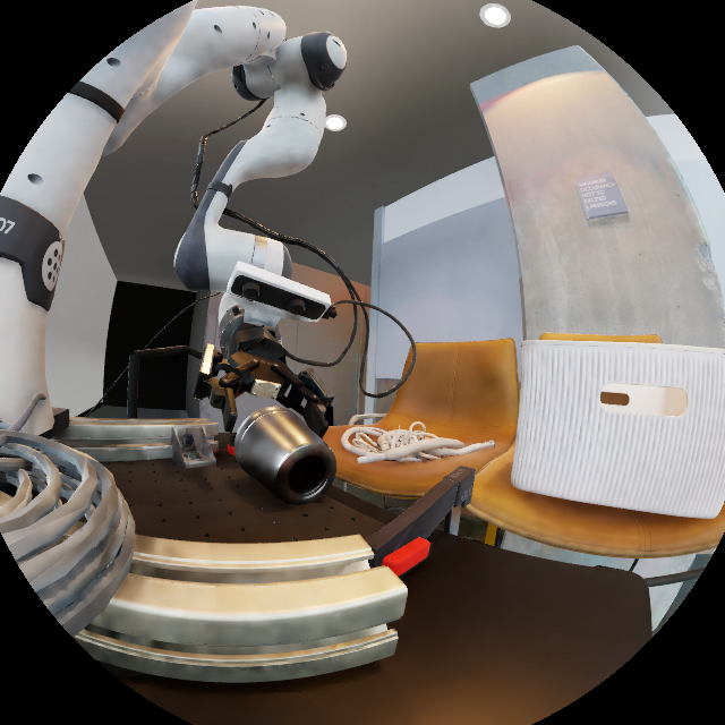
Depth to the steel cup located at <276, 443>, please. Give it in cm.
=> Around 19.5 centimetres
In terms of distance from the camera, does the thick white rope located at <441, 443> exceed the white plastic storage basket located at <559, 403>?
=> Yes
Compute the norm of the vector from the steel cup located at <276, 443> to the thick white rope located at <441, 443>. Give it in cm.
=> Around 34.7 centimetres
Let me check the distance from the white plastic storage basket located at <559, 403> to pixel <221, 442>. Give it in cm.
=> Around 46.8 centimetres
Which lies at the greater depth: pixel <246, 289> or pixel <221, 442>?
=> Pixel <221, 442>
